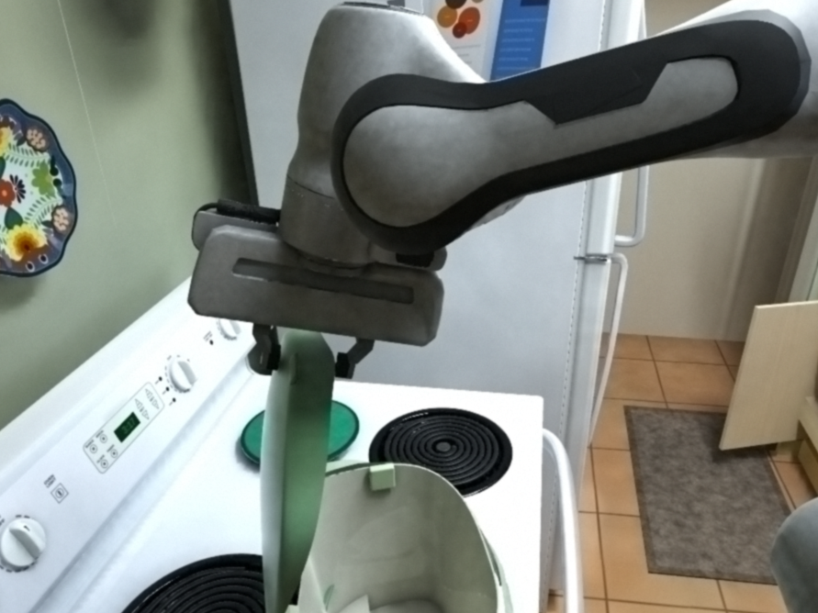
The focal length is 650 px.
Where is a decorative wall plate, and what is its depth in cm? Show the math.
Location: (25, 177)
Endpoints: (0, 100), (16, 277)
Span in the image = sqrt((16 - 0)^2 + (277 - 100)^2) = 178 px
Physical span ≈ 20.7 cm
Distance = focal length * physical span / span in the image = 650 * 20.7 / 178 = 75.6 cm
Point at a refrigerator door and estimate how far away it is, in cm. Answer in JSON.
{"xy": [599, 271], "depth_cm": 135.8}
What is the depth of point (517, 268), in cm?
137.1
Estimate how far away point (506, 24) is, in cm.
115.1
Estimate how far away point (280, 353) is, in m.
0.543
